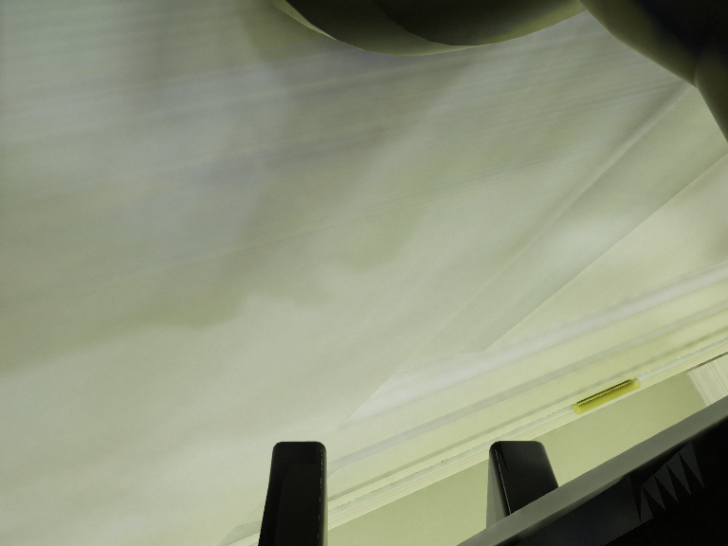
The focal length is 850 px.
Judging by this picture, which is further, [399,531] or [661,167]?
[399,531]

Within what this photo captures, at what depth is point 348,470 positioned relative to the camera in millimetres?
512

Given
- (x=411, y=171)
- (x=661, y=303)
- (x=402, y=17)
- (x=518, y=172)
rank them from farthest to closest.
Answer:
(x=661, y=303) > (x=518, y=172) > (x=411, y=171) > (x=402, y=17)

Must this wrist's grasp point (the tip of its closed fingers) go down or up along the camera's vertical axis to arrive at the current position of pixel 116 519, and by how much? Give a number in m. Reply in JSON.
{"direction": "down", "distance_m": 0.056}

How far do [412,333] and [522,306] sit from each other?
0.062 metres

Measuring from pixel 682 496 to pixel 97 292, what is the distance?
87mm

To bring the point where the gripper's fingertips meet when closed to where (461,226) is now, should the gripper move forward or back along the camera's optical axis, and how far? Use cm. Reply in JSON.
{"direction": "forward", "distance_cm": 4.2}

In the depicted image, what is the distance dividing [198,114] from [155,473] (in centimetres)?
19.3

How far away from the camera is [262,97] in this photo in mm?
92

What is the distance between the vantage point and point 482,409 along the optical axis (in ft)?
1.715

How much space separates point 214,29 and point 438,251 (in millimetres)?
102

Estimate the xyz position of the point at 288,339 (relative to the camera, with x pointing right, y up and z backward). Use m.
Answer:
(-0.016, -0.015, -0.186)

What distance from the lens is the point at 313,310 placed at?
0.570ft

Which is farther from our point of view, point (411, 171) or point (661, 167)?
point (661, 167)

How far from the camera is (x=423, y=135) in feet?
0.390

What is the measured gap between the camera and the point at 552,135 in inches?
5.54

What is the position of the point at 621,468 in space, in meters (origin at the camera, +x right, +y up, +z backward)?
(0.021, -0.016, -0.069)

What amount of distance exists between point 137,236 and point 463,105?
4.7 cm

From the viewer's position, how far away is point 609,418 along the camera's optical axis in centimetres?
103.1

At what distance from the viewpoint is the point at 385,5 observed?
7.2 centimetres

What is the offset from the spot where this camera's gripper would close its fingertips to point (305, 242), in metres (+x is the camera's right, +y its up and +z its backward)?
(-0.016, 0.039, -0.014)

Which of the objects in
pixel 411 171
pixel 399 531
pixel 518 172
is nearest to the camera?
pixel 411 171

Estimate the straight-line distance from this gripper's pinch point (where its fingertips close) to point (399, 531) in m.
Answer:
0.803

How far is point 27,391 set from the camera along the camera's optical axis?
145mm

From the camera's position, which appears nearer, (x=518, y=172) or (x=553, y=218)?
(x=518, y=172)

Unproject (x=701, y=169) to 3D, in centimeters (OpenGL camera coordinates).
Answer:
(8.3, 2.5, -20.9)

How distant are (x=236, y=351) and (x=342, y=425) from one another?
169 mm
